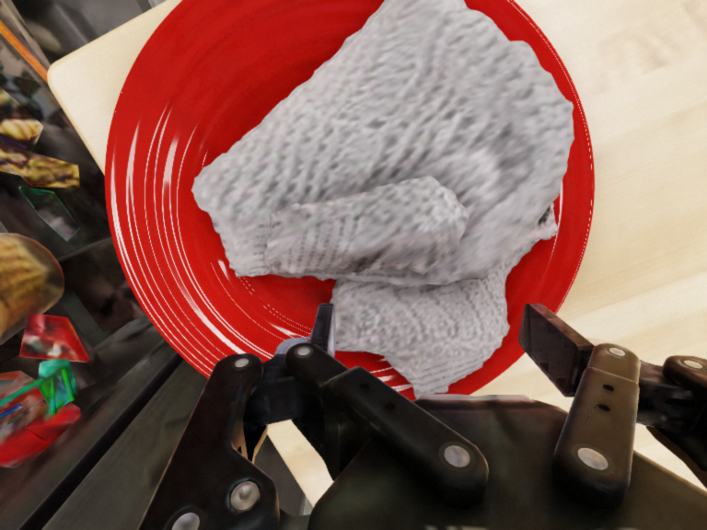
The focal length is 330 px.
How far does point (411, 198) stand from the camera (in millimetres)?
127

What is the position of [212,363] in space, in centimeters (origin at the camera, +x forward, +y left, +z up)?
(20.7, 8.8, -6.2)

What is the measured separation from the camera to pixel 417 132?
0.130 metres

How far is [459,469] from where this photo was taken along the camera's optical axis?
0.203ft

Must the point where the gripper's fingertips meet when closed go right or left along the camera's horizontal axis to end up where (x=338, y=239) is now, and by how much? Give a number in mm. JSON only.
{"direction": "left", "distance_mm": 41}

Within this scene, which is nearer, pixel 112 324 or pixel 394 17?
pixel 394 17

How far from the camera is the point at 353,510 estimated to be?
62 mm

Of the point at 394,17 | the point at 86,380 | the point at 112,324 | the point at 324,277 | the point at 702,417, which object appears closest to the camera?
the point at 702,417

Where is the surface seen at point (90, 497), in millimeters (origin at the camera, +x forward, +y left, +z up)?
(359, 286, -253)

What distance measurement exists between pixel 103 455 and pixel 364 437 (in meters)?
0.463

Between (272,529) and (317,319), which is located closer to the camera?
(272,529)

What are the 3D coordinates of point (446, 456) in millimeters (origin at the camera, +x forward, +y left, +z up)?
(64, -18, -37)

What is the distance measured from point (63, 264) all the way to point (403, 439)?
1.124 meters

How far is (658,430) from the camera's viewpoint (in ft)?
0.340

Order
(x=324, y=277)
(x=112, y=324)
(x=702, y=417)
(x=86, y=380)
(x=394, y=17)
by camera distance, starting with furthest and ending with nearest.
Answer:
(x=112, y=324) > (x=86, y=380) > (x=324, y=277) > (x=394, y=17) > (x=702, y=417)

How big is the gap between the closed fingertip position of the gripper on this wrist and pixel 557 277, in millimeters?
89

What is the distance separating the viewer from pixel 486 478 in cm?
6.2

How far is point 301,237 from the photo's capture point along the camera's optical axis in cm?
15.2

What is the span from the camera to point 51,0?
0.956 meters

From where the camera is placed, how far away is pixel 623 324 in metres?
0.225

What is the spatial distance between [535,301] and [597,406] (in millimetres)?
132

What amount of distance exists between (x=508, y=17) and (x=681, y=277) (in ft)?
0.648

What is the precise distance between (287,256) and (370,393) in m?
0.095

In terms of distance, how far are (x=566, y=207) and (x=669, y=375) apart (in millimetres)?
107

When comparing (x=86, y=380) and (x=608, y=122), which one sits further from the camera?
(x=86, y=380)

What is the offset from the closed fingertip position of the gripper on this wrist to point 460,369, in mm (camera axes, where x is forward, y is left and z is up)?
(27, -28, -39)

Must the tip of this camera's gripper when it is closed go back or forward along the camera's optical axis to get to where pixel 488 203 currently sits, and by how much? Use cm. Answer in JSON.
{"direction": "back", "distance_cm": 3.3}
